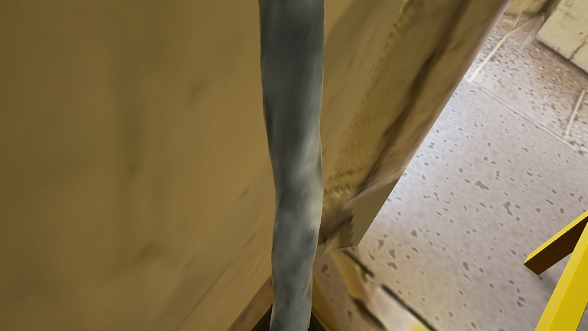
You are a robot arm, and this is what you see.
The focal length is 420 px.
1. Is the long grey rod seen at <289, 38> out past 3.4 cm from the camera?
Yes
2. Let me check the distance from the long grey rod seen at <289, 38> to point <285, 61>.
0.5 cm
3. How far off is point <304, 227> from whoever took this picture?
11.7 cm
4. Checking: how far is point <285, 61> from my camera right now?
8.3 cm
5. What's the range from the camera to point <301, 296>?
13.3 cm
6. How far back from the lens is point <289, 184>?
10.5 cm
